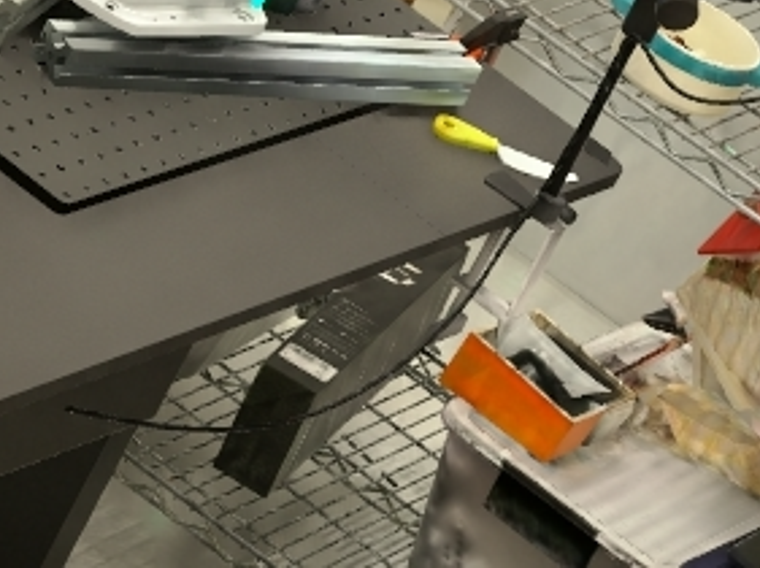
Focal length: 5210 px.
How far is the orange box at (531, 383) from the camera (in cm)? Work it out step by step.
Actual size: about 14.7 cm
Edge pixels: (471, 330), (589, 434)
Size in pixels = sqrt((589 - 471)^2 + (434 - 330)^2) = 157 px
Distance = focal length * actual size / size in pixels = 5210 * 14.7 / 157 = 487.8 cm
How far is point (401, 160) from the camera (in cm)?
411.0
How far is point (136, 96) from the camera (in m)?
3.967
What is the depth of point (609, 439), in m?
4.895
